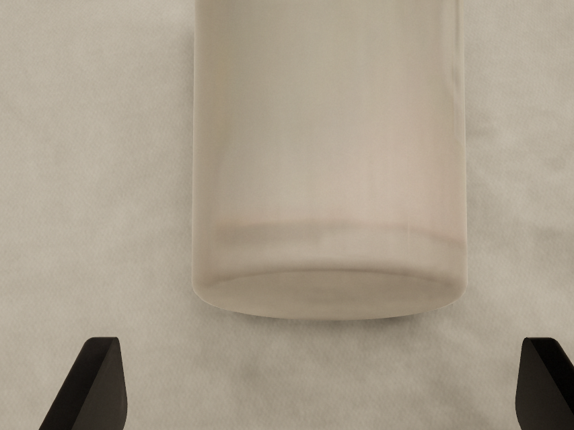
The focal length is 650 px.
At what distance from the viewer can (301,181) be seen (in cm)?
16.3

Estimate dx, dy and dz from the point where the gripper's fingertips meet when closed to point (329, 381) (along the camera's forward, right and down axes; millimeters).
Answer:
(76, 7, 29)

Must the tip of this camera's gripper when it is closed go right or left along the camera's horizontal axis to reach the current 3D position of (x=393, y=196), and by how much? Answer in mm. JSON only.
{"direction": "right", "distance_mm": 19}

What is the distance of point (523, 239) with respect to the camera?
242mm

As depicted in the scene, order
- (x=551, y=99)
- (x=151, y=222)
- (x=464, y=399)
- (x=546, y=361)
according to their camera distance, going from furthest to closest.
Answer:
(x=551, y=99) → (x=151, y=222) → (x=464, y=399) → (x=546, y=361)

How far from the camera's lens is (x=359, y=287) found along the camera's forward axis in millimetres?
176

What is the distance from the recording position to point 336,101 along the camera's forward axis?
16.7cm

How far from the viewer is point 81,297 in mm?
241

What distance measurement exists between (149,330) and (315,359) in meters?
0.061

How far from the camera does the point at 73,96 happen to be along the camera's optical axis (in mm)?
268

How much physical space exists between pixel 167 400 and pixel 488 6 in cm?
21.5

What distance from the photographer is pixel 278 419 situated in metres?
0.223

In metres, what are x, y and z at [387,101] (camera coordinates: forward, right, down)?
(0.169, 0.026, -0.030)

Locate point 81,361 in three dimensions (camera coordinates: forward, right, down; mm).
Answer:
(126, -40, 29)

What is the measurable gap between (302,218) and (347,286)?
27 millimetres

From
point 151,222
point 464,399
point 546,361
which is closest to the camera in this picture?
point 546,361

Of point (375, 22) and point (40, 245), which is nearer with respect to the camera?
point (375, 22)

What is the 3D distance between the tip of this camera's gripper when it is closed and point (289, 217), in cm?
3.1

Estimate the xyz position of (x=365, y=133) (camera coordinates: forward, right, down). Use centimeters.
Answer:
(16.5, 2.0, -2.1)

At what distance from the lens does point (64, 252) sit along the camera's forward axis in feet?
0.815

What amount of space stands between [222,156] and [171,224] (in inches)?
3.01

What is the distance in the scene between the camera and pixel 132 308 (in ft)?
0.781

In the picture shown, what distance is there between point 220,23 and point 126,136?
8.5 cm

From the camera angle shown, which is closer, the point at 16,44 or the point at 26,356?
the point at 26,356

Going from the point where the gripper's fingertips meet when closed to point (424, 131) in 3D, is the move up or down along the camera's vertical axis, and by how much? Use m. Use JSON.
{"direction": "up", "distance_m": 0.052}

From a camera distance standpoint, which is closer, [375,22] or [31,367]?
[375,22]

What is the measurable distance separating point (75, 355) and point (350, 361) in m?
0.099
